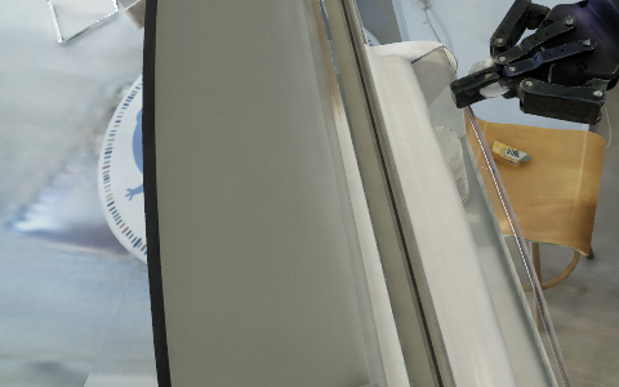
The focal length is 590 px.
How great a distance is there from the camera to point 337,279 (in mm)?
258

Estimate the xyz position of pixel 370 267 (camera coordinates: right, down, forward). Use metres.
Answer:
(0.032, 0.039, 0.308)

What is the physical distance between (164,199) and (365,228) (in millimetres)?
107

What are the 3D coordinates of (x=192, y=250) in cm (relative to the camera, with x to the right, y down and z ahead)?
(-5.6, 2.8, 28.9)

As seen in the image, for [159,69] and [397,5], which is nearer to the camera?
[159,69]

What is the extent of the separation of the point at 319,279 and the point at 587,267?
6.365ft

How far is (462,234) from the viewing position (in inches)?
16.61

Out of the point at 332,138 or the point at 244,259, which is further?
the point at 332,138

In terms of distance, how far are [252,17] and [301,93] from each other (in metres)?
0.076

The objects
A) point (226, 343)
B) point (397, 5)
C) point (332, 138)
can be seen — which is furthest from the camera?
point (397, 5)

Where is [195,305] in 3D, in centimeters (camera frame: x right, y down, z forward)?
(-5.2, 5.1, 27.4)

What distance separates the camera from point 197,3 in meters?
0.385

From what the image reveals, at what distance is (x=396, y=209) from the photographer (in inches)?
12.84

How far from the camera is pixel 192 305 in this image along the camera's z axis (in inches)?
10.80

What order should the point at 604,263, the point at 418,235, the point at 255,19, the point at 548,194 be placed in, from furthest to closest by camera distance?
the point at 604,263 → the point at 548,194 → the point at 418,235 → the point at 255,19

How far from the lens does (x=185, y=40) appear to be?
0.370 m

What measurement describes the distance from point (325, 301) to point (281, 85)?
0.424ft

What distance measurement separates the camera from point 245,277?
0.895 feet

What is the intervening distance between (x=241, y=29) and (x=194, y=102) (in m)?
0.057

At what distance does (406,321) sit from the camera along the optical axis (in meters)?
0.294

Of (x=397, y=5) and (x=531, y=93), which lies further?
(x=397, y=5)

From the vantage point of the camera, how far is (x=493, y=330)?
0.384 meters

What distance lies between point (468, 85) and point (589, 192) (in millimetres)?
1179
